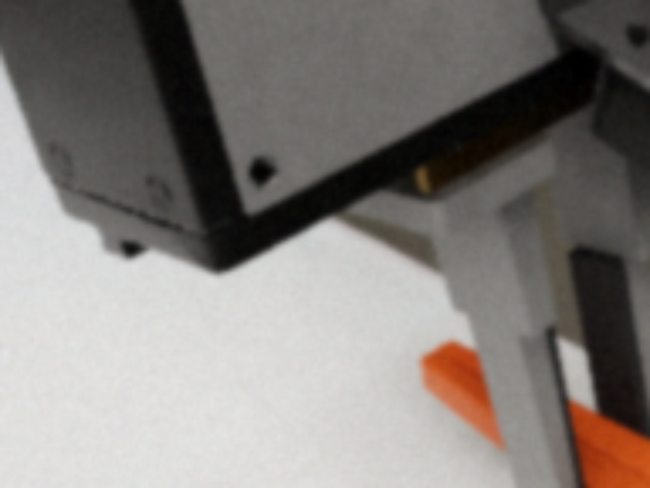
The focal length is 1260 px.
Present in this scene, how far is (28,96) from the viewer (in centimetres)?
18.7

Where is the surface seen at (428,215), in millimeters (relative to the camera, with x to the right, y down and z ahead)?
(16, -4, 191)

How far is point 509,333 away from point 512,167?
40 mm

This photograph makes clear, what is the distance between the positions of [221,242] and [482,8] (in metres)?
0.052

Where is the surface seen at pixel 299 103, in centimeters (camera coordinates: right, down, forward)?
(-0.3, -1.8, 16.6)

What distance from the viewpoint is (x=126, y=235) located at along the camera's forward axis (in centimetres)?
18.2

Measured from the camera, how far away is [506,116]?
189mm

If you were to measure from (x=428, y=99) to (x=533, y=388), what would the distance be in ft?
0.236

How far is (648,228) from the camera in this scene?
0.233m

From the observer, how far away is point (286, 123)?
6.52 inches

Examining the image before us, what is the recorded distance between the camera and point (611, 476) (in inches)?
9.62

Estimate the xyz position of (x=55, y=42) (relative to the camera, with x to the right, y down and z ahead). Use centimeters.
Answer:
(-3.4, -2.6, 17.1)

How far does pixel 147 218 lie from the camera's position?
173mm

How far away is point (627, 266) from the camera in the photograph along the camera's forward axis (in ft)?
0.781

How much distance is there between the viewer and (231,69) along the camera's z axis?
0.159 meters
